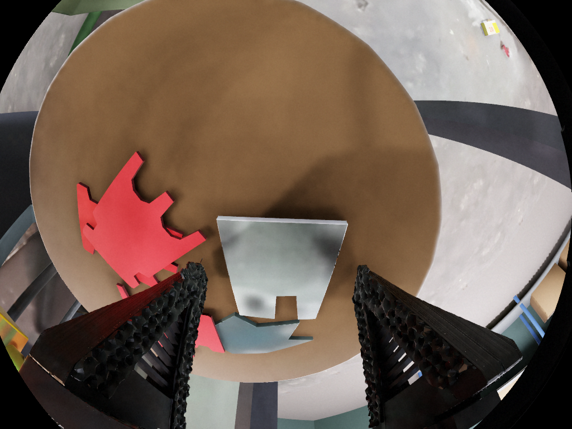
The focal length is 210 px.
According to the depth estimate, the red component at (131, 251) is 3.7 inches from the camera.
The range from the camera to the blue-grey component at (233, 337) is 5.0 inches.
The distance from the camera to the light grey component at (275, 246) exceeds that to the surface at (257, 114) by 0.8 inches.
